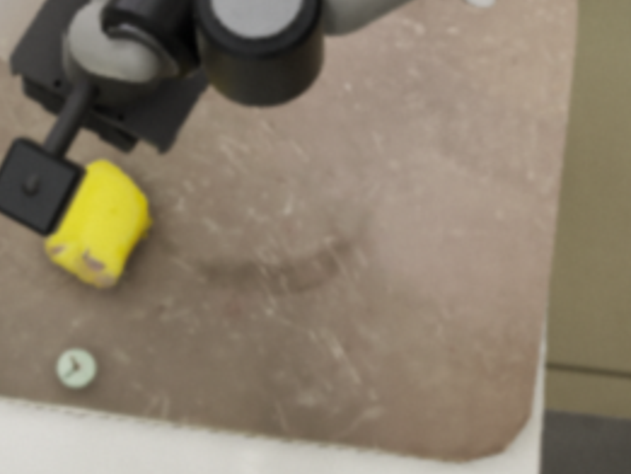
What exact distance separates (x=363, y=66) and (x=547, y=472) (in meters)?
0.668

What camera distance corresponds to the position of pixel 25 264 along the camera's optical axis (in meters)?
1.444

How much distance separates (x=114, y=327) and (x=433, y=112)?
0.248 m

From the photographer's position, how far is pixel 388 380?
1.445 m

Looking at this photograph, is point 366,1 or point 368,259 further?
point 368,259

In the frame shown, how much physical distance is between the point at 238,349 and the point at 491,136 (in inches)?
8.54

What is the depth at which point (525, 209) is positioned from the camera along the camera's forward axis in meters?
1.492

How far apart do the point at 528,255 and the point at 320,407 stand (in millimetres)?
166

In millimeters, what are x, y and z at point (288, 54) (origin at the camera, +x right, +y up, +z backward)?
(-13, 89, -1157)

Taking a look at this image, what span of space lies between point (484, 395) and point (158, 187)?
23.9cm

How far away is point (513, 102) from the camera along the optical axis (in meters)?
1.515

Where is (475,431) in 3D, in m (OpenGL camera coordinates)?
(0.097, -0.118, -1.440)

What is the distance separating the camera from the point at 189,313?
144.5cm

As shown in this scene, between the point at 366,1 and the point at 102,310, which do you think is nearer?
the point at 366,1

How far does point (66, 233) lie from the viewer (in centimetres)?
142.9

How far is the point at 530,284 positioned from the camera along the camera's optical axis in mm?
1476

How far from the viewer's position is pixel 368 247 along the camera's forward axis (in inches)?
57.95

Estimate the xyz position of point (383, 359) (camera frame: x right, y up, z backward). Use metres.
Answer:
(0.041, -0.075, -1.449)

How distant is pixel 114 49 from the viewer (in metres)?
1.211

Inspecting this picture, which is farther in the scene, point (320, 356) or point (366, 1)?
point (320, 356)

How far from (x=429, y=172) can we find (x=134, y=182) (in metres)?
0.186
